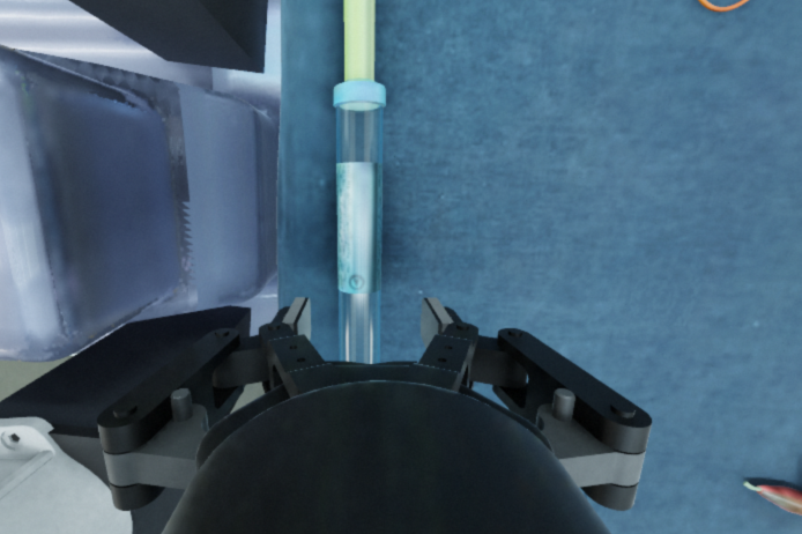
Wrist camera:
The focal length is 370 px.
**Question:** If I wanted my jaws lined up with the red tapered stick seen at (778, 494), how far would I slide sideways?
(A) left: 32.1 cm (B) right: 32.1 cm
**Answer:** (B)

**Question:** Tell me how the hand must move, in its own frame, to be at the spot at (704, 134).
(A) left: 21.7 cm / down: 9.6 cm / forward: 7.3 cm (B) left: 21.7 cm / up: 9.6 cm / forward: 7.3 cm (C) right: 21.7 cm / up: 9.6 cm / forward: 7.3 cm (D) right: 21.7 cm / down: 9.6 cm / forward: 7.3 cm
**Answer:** (C)

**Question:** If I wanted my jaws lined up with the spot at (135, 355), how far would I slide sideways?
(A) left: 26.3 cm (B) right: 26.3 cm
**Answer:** (A)

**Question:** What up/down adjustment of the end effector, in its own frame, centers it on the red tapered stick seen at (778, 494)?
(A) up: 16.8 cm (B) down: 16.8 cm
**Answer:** (B)

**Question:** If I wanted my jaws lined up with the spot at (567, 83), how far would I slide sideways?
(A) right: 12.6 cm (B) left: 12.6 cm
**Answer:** (A)

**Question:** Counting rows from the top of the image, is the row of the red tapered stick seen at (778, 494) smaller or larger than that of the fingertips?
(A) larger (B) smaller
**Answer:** (A)

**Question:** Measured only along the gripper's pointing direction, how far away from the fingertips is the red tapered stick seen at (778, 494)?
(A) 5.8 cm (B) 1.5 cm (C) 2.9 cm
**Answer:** (A)

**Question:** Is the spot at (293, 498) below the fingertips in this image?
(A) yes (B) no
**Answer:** (A)

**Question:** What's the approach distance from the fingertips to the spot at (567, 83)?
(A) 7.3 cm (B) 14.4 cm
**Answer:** (A)

